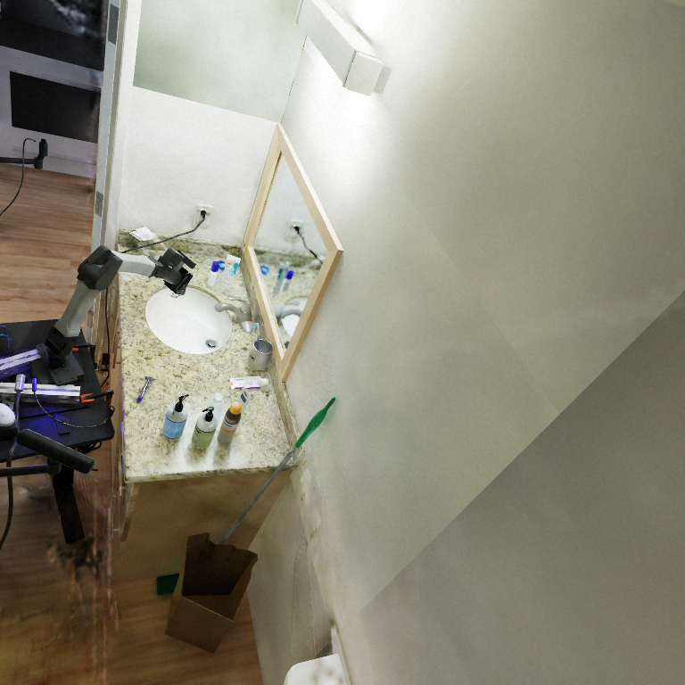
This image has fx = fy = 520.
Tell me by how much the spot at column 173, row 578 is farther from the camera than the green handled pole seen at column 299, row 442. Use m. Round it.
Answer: 0.5 meters
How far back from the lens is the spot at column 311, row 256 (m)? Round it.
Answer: 1.8 meters
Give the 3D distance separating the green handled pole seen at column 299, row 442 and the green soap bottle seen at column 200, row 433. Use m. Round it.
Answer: 0.3 meters
